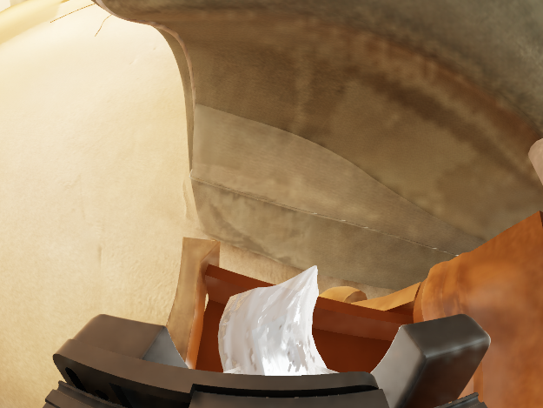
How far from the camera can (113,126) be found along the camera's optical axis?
0.736 metres

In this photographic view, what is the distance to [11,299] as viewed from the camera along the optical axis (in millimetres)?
367

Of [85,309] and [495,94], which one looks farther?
[85,309]

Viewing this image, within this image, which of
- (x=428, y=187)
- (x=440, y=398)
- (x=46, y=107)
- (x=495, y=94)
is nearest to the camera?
(x=440, y=398)

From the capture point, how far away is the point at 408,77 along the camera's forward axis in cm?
16.7

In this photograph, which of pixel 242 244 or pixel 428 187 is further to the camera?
pixel 242 244

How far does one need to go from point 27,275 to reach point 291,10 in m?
0.754

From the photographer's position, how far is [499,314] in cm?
8.3

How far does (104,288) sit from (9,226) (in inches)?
15.92

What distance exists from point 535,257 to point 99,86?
130.0cm

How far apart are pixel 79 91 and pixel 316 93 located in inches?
44.15

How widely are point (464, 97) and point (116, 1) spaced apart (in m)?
0.239

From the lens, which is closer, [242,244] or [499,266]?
[499,266]

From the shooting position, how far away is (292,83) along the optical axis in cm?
24.9

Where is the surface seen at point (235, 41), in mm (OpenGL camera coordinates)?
(-33, 145, -194)

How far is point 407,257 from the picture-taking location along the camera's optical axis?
1.759ft

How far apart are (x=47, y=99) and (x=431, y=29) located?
4.377ft

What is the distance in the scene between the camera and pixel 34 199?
0.525m

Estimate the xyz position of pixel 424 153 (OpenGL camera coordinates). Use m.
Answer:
(0.194, 0.065, -0.280)

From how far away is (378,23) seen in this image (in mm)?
86

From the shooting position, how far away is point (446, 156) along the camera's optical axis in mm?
261

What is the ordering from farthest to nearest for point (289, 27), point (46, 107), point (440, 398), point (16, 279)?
point (46, 107) → point (16, 279) → point (289, 27) → point (440, 398)

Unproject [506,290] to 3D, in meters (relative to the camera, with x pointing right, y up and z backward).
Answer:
(0.116, -0.043, -0.082)
